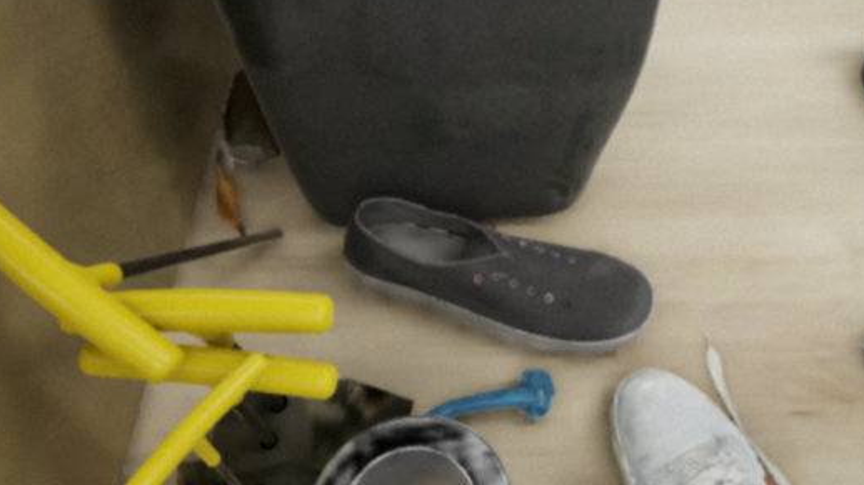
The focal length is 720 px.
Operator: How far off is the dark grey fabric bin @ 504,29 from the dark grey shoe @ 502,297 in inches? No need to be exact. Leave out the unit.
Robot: 8
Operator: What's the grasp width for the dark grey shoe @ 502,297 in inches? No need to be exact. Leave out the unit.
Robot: 3
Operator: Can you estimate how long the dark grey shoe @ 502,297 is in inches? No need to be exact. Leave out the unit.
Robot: 9
